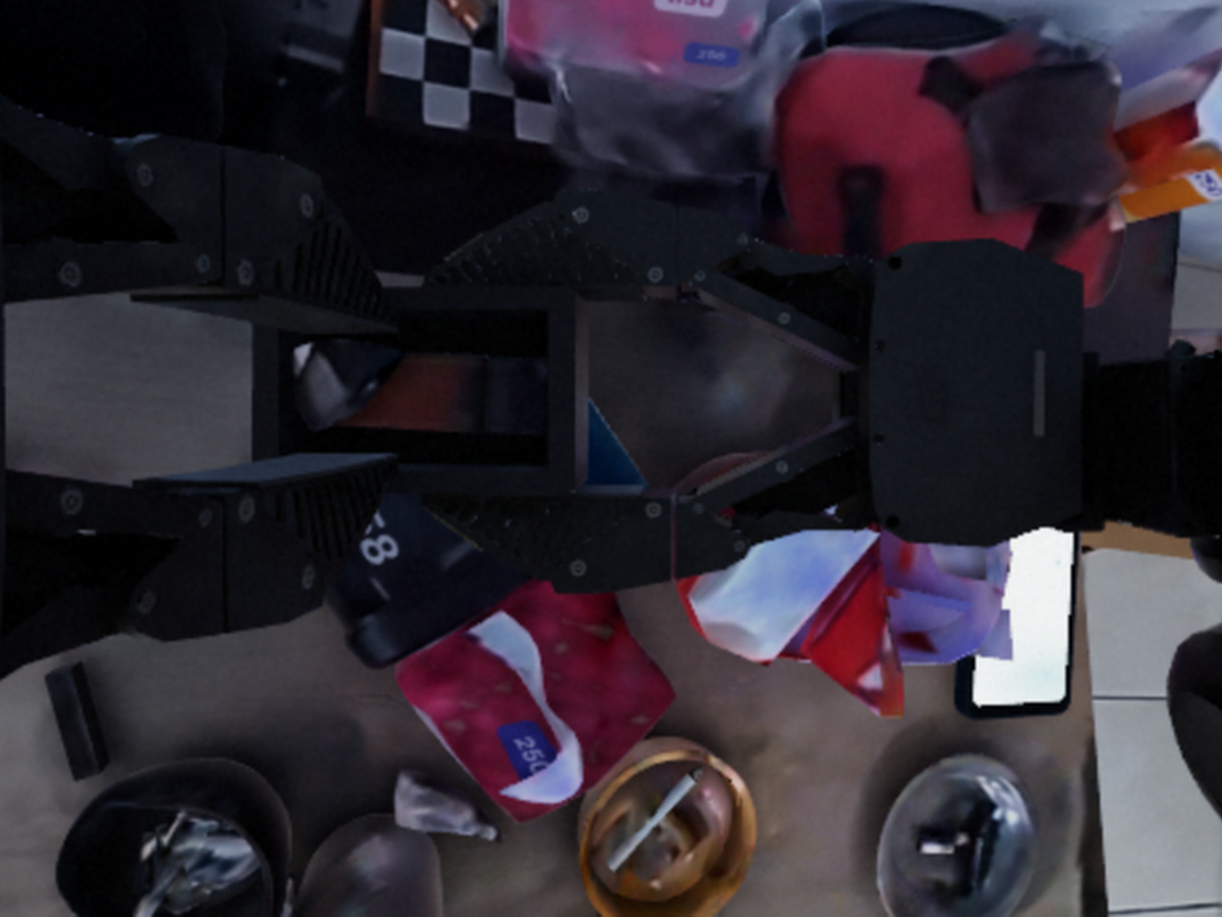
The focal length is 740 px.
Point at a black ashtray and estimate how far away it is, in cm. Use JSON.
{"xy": [107, 817], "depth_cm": 32.2}
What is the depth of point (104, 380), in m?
0.341
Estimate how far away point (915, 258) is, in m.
0.195
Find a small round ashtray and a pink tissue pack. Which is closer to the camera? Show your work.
Small round ashtray: at (693, 854), depth ≈ 41.4 cm
Pink tissue pack: at (687, 96), depth ≈ 59.0 cm
Depths: 41.4 < 59.0
Closer: small round ashtray
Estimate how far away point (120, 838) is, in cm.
33.2
